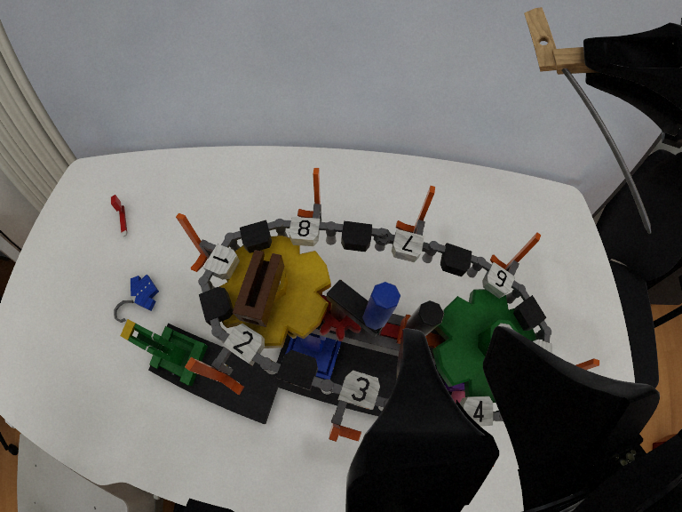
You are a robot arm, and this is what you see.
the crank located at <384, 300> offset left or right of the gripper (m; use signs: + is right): -0.024
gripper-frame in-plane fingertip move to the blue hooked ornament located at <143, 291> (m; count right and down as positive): (-0.327, 0.087)
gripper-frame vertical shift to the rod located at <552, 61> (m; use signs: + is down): -0.148
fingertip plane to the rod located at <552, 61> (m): 0.075
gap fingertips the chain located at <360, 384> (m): 0.079
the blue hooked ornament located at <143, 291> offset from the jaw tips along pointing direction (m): 0.222
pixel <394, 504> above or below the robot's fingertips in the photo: below
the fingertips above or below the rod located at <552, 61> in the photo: below
